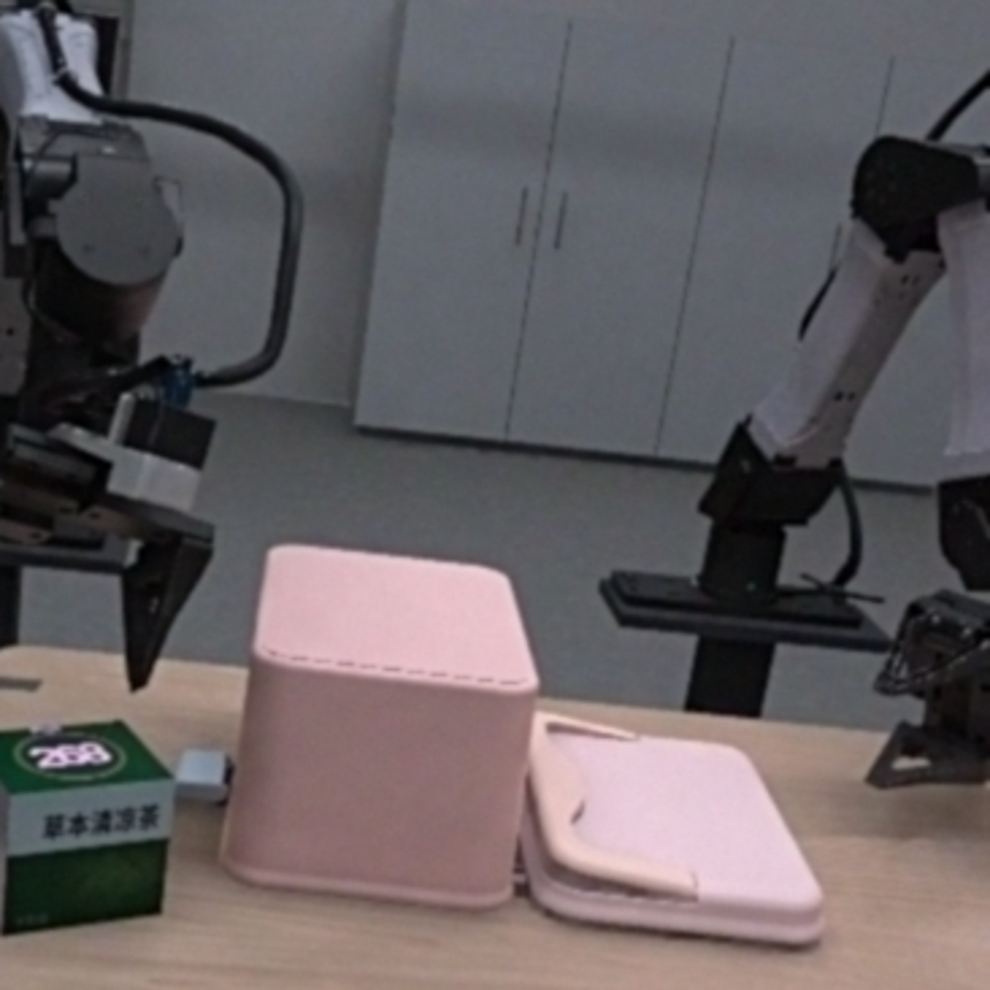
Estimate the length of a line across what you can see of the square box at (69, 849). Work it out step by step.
Actual size ≈ 10.2 cm
Endpoints: (60, 725), (75, 927)
Apparent size = sqrt((75 - 60)^2 + (927 - 725)^2) = 203 px
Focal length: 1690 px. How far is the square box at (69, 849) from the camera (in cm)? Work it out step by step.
Depth = focal length * actual size / apparent size = 1690 * 10.2 / 203 = 84.9 cm
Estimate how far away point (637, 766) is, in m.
1.019
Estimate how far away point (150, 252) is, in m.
0.776
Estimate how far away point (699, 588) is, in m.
1.404
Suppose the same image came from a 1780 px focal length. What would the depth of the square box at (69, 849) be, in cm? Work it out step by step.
Depth = focal length * actual size / apparent size = 1780 * 10.2 / 203 = 89.4 cm
